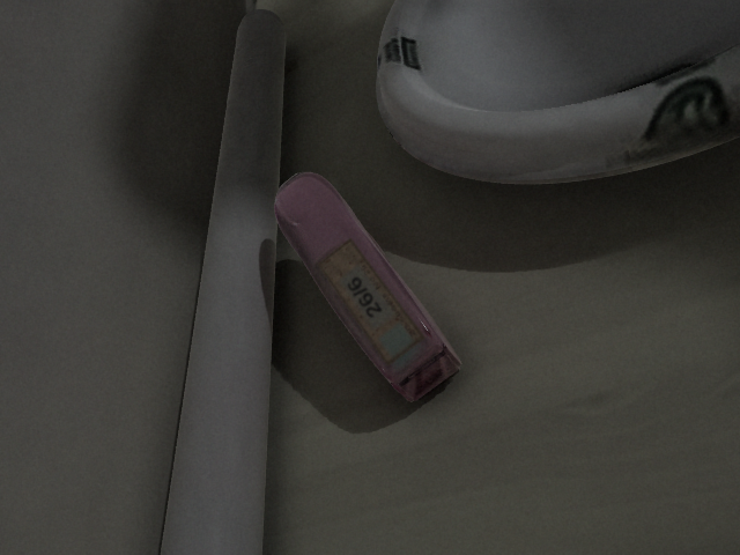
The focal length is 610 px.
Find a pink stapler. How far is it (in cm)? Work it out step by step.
Position in the image: (364, 275)
Endpoints: (331, 306), (390, 263)
Size in the image = √((390 - 331)² + (306 - 263)²) = 73 px
Actual size ≈ 2.7 cm
Depth = focal length × actual size / size in the image = 610 × 2.7 / 73 = 22.6 cm
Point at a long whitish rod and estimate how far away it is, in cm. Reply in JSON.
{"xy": [221, 516], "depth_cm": 20.3}
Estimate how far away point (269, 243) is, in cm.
29.5
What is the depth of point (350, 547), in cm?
20.4
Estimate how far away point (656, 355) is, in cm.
18.4
